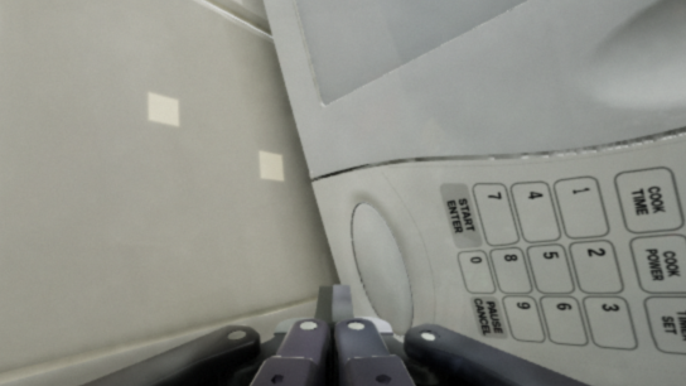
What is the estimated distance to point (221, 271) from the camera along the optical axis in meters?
0.139

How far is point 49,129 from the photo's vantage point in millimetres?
104

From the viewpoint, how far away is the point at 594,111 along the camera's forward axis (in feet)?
0.312

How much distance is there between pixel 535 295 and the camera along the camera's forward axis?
0.370 ft

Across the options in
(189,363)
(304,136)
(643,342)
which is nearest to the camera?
(189,363)

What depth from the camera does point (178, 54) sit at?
0.474 feet

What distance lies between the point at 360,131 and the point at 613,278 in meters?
0.100

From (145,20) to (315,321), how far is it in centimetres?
13.8

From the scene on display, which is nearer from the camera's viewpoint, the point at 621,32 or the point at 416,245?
the point at 621,32

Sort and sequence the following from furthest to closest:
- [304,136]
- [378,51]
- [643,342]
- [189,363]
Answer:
[304,136] → [378,51] → [643,342] → [189,363]

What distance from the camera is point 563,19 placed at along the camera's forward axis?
96mm

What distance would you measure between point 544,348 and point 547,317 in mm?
13

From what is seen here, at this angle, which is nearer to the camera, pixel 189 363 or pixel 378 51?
pixel 189 363

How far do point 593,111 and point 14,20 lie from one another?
0.177 meters

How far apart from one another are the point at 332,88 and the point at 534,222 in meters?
0.098

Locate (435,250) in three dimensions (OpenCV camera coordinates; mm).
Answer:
(37, 23, 131)

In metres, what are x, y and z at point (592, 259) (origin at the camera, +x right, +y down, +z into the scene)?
(0.075, 0.020, 0.101)

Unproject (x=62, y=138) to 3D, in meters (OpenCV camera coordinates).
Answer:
(-0.092, -0.018, 0.107)

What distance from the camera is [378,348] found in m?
0.077

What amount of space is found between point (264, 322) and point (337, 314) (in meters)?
0.062

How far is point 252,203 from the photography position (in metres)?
0.159

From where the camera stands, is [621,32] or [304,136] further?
[304,136]

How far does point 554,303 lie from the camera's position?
0.360 ft
